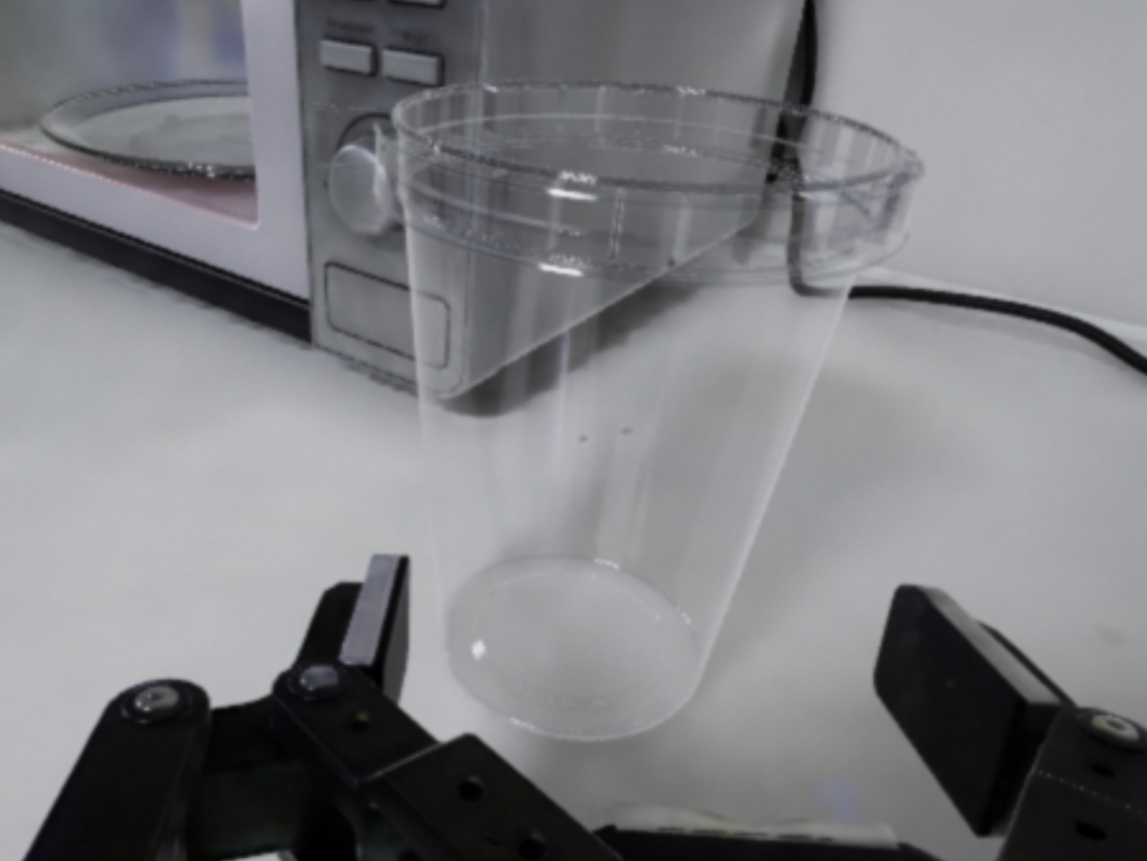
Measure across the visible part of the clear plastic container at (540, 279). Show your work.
Real size ≈ 15.7 cm
Edges: (588, 740), (616, 82)
Apparent size = √((616 - 588)² + (740 - 82)²) = 659 px
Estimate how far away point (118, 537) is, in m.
0.267
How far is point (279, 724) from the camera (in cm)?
10.3
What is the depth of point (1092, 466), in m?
0.331
